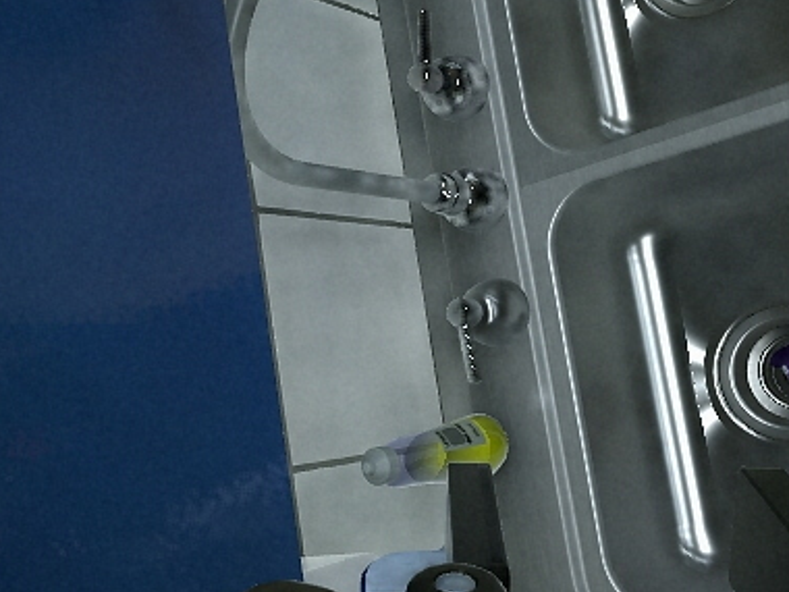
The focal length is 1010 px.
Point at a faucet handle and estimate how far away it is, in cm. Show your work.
Location: (420, 73)
Edge pixels: (425, 10), (425, 92)
Apparent size = 92 - 10 = 82 px
Actual size ~ 7.0 cm
Depth = focal length * actual size / apparent size = 1010 * 7.0 / 82 = 86.2 cm
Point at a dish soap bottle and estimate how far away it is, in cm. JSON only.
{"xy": [422, 468], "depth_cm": 78.4}
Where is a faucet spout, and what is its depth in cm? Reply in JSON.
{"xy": [327, 177], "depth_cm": 72.3}
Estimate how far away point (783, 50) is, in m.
0.844
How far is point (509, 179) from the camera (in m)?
0.869
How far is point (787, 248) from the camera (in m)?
0.844
